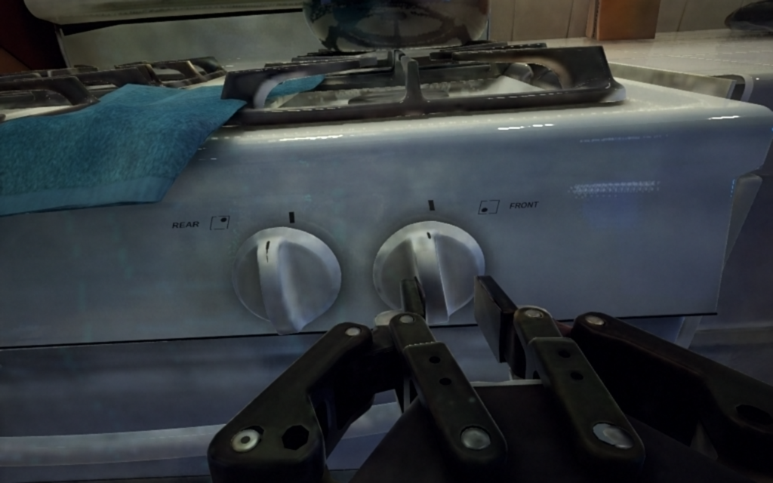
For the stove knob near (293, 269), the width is 5.5 cm.
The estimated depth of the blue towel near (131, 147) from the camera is 16.4 cm.
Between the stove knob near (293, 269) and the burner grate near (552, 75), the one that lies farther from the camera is the burner grate.
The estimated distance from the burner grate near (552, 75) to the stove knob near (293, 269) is 26.1 cm.
